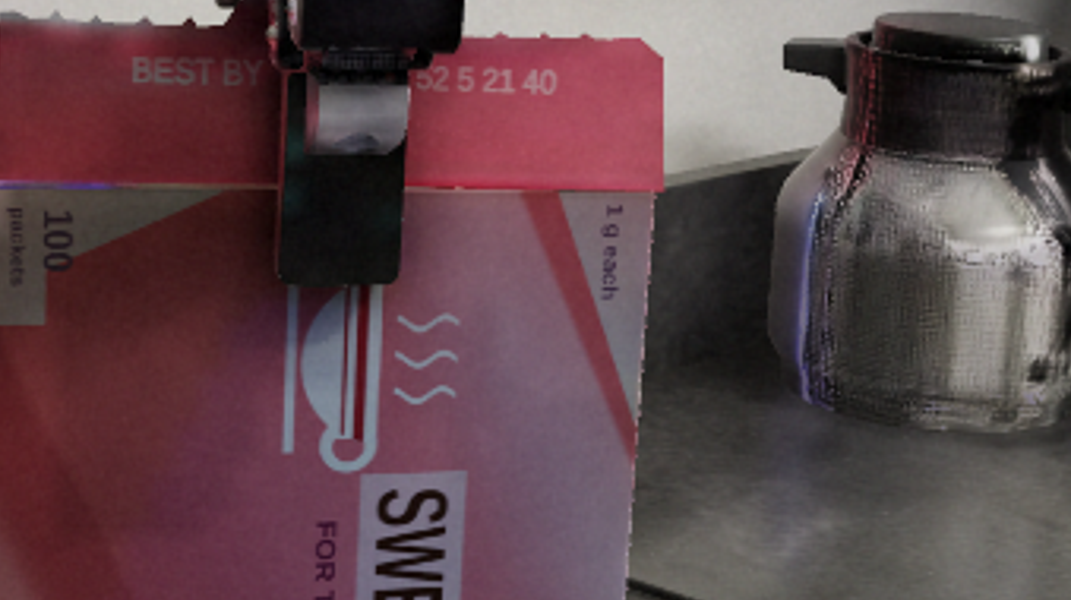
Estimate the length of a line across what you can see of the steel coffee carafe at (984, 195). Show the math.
Actual size ≈ 18.9 cm
Edge pixels: (970, 432), (996, 16)
Size in pixels = sqrt((996 - 970)^2 + (432 - 16)^2) = 417 px
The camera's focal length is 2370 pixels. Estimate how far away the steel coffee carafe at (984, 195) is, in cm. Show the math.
Distance = focal length * actual size / size in pixels = 2370 * 18.9 / 417 = 107.4 cm
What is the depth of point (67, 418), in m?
0.419
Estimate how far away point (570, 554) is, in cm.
45.2
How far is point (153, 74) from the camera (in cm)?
41.0
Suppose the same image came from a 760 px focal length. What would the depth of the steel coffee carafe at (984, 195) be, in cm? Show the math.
Distance = focal length * actual size / size in pixels = 760 * 18.9 / 417 = 34.4 cm
